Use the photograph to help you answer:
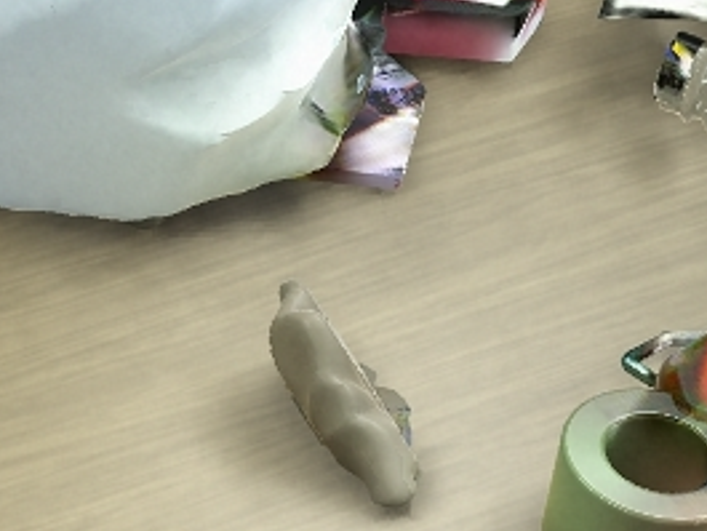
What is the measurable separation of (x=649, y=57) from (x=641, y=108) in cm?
3.7

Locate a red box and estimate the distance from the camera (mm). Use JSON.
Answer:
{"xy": [428, 17], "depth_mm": 2428}

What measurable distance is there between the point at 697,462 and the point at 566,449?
0.193ft

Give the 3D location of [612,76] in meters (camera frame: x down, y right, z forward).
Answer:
(-0.085, 0.116, 2.452)

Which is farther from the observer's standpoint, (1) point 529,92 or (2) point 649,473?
(1) point 529,92

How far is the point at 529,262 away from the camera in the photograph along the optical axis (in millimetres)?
2347

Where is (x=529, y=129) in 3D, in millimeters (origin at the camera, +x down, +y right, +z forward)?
(-60, 78, 2415)

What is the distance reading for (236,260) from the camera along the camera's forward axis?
232.2 cm

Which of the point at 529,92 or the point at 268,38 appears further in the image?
the point at 529,92

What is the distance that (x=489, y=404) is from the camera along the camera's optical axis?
227.5 centimetres

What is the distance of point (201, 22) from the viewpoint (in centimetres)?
223.1

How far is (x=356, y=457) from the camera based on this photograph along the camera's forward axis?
221.8cm

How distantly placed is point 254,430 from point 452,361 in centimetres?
9.9

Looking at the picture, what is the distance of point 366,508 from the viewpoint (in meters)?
2.218

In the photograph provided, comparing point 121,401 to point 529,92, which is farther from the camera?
point 529,92

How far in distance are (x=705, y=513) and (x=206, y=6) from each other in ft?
0.958

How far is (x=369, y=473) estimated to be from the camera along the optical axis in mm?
2215

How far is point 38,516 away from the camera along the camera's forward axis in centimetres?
218.8
